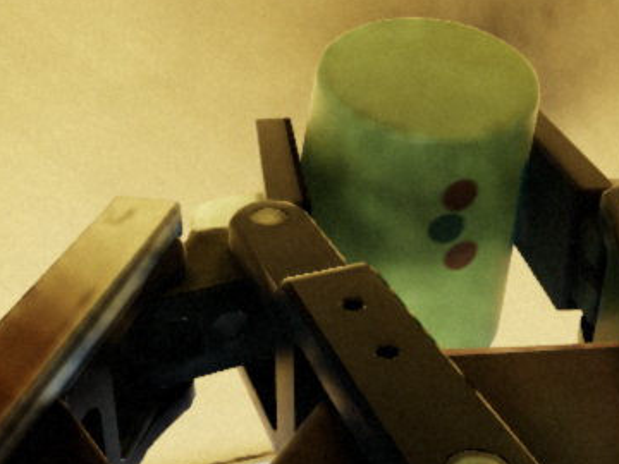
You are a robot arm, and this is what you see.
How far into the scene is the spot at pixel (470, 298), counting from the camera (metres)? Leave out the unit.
0.157

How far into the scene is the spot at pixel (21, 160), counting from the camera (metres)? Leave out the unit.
0.209

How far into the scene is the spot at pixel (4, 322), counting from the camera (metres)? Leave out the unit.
0.094

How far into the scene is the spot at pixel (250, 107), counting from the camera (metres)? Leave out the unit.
0.203

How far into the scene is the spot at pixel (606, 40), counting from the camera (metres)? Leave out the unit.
0.198

